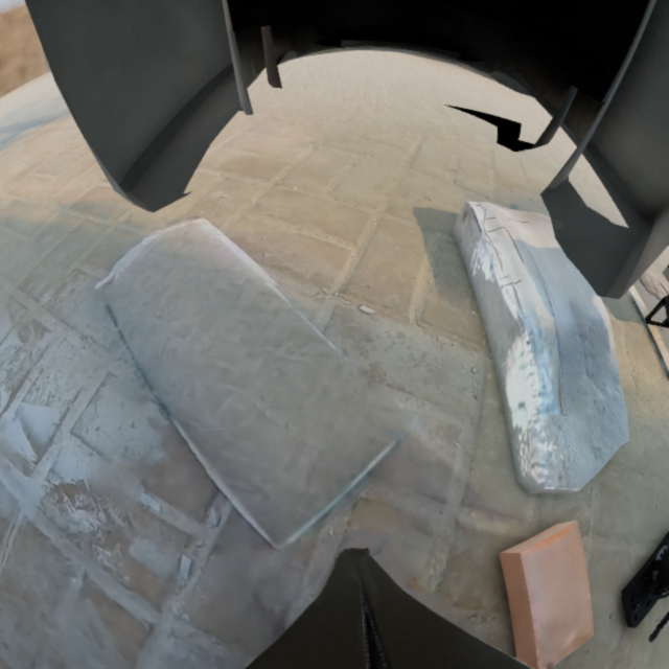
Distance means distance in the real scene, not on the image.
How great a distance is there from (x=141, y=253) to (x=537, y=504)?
63.7 centimetres

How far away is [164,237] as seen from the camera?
46.2 cm

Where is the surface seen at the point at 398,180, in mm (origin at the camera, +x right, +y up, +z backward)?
(134, 322, -629)

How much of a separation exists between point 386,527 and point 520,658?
0.726 feet

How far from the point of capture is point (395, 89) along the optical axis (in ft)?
3.793

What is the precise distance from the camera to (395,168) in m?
0.659

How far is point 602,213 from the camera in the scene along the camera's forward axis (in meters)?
0.764

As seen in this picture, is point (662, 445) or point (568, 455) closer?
point (568, 455)

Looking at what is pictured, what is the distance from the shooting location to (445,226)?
55.2 centimetres

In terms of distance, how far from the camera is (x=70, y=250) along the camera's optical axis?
1.450 feet

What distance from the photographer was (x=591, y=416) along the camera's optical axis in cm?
31.7

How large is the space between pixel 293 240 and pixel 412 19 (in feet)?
1.590

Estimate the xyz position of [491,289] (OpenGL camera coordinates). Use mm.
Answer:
(214, 62, -411)

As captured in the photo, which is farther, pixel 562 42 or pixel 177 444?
pixel 177 444

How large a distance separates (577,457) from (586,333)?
16.7 centimetres

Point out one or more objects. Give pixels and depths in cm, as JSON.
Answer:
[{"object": "white block", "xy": [572, 399], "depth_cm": 32.5}, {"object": "orange brick", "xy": [550, 627], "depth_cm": 17.2}]

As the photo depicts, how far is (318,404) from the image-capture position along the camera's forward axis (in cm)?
34.5

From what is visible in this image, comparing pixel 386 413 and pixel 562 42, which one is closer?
pixel 562 42
